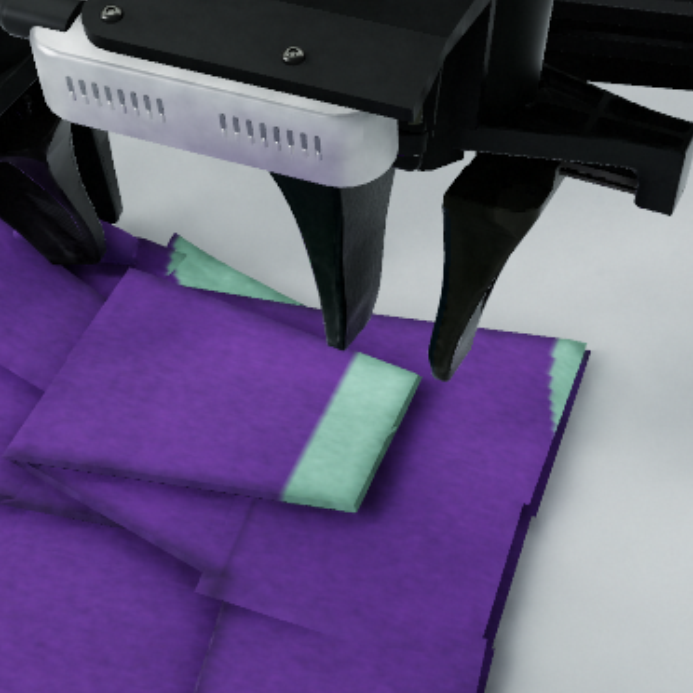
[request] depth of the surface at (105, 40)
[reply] 14.8 in
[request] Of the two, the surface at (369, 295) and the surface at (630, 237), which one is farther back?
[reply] The surface at (630, 237)
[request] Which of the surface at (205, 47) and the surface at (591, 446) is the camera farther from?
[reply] The surface at (591, 446)
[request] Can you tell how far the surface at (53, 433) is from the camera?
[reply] 20.6 in
